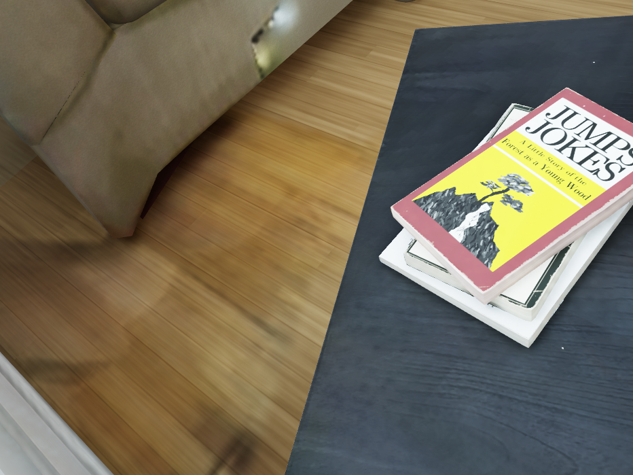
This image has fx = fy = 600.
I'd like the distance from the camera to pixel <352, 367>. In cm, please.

44.0 cm.

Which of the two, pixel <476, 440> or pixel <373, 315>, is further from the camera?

Pixel <373, 315>.

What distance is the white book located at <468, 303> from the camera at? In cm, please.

43.3 cm.

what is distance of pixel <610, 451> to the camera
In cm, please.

36.1 cm.

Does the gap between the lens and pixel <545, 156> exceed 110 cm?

No.

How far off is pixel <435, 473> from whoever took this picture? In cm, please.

38.1 cm.

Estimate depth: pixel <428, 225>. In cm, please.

44.4 cm.

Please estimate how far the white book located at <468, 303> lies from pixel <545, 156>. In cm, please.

12.8 cm.

